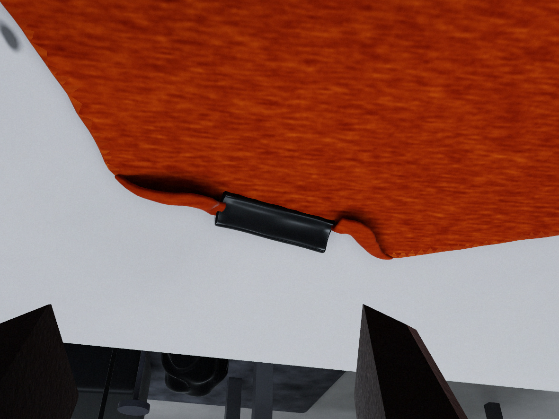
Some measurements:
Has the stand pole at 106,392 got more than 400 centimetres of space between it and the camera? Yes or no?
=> no
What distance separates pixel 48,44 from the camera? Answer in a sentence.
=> From the lens, pixel 48,44 is about 15.4 centimetres away.
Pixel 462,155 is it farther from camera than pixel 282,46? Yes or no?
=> yes
